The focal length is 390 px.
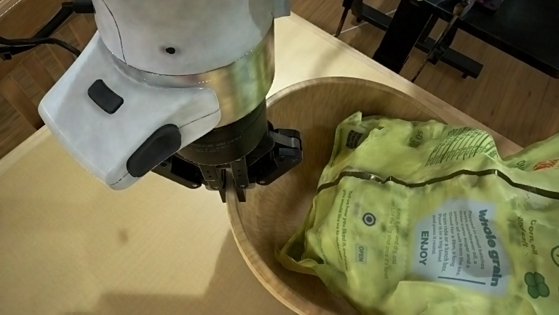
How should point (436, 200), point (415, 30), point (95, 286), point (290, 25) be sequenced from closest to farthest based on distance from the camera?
point (436, 200) < point (95, 286) < point (290, 25) < point (415, 30)

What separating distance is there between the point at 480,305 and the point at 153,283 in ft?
1.118

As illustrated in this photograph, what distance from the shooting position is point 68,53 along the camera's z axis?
580mm

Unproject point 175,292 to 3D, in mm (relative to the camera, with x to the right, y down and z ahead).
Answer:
(-120, 156, 450)

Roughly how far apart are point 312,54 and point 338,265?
0.378m

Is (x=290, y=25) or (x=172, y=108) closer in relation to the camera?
(x=172, y=108)

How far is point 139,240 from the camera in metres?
0.473

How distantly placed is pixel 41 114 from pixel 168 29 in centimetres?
9.2

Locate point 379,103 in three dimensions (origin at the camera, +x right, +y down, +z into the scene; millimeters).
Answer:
(123, -66, 477)

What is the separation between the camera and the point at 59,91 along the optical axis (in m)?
0.199

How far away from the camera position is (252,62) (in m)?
0.192

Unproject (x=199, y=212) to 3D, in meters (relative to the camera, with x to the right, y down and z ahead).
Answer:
(-0.102, 0.070, 0.498)

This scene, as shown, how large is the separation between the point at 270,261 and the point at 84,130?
10.89 inches

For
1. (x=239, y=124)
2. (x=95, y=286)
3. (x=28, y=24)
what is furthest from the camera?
(x=28, y=24)

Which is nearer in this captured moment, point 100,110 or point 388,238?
point 100,110

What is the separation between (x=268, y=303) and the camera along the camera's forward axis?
1.493 ft

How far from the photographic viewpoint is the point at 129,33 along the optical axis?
0.539ft

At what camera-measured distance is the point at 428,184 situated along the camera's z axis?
362 millimetres

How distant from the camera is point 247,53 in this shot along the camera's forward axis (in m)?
0.184

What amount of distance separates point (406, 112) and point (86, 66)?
1.213 ft

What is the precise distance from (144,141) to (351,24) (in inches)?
69.47

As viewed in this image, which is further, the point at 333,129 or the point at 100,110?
the point at 333,129

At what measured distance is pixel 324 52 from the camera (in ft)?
2.127
